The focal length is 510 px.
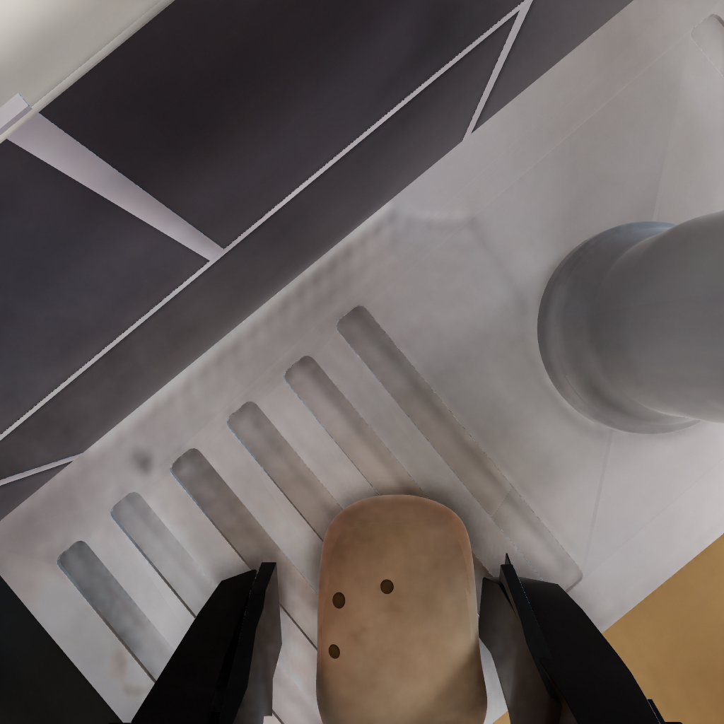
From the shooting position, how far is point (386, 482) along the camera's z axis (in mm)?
133

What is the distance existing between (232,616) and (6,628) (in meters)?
0.066

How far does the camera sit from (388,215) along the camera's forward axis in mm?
132

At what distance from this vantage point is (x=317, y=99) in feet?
0.201

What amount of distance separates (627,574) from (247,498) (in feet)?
0.329

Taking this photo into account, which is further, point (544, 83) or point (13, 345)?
point (544, 83)

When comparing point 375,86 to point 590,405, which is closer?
point 375,86

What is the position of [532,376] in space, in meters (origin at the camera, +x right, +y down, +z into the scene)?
(0.044, 0.004, 0.132)

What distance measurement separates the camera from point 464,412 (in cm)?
13.2

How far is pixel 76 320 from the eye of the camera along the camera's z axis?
0.066m

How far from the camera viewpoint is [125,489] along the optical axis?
0.432ft

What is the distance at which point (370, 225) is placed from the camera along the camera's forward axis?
132mm

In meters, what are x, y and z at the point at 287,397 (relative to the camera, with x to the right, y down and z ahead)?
(-0.019, 0.009, 0.132)

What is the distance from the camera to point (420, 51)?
0.070 m

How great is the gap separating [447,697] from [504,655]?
0.019m

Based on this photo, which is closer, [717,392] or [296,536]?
[717,392]

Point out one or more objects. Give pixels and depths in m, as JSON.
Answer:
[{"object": "beige potato", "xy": [418, 662], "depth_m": 0.097}]

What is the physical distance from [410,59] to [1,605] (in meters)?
0.151
